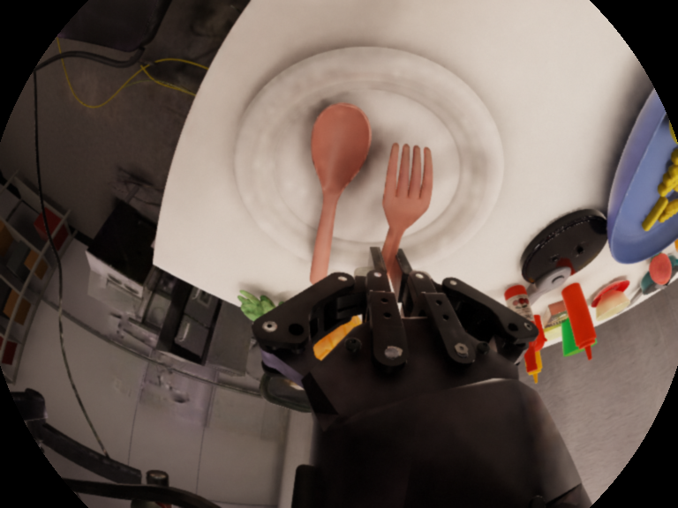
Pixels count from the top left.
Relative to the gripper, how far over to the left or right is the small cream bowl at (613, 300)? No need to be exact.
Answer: 0.43 m right
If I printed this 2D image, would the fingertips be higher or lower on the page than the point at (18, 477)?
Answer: higher
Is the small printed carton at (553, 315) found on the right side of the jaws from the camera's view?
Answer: yes
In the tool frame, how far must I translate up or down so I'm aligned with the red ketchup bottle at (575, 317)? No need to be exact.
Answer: 0.10 m down
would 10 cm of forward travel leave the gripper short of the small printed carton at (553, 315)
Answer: no
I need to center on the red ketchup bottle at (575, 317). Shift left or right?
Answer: right
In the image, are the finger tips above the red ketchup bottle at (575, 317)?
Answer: yes
